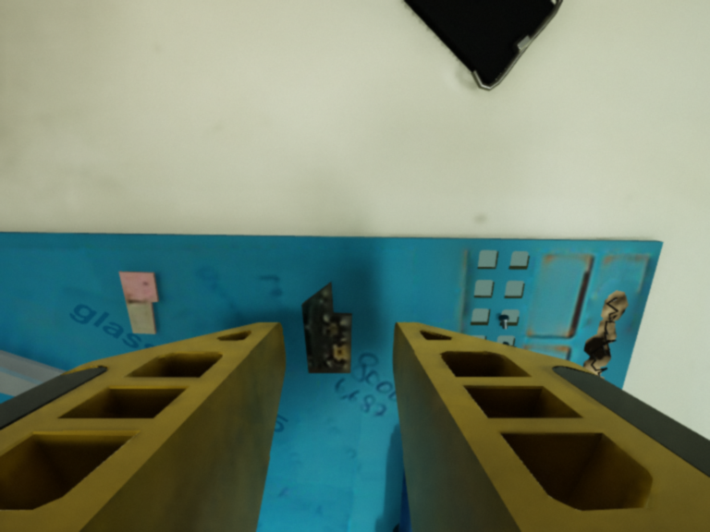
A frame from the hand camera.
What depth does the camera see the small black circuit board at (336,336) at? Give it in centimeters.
9.7 centimeters
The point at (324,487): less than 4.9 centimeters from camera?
no
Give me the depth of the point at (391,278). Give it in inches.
3.7 inches
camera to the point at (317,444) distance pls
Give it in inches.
4.3 inches
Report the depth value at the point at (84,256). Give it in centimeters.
9.0 centimeters
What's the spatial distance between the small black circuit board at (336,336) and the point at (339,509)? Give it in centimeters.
6.7 centimeters
